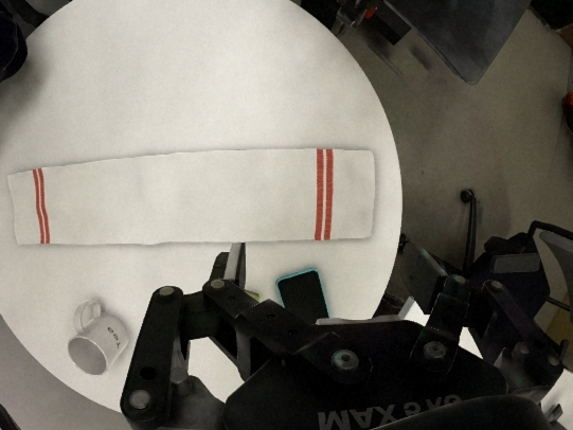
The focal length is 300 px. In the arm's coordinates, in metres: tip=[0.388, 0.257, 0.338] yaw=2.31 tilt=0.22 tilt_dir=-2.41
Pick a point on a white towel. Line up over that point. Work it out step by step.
White towel: at (198, 194)
Going straight down, the gripper lands at: (286, 199)
Error right in the picture ~ -0.135 m
Error up in the picture ~ 0.007 m
Picture right, in the arm's axes = (cos(yaw), sin(yaw)) = (cos(2.31), sin(2.31)) = (-0.674, 0.739)
Picture up, in the arm's axes = (-sin(yaw), cos(yaw)) = (-0.739, -0.674)
Move = error right * picture right + error up * picture up = -0.135 * (-0.674, 0.739) + 0.007 * (-0.739, -0.674) = (0.086, -0.104) m
New position = tip + move = (0.388, 0.257) + (0.086, -0.104) = (0.474, 0.153) m
Distance to move = sqrt(0.086**2 + (-0.104)**2) = 0.135 m
Lined up before the move (within 0.02 m)? 0.135 >= 0.02, so no
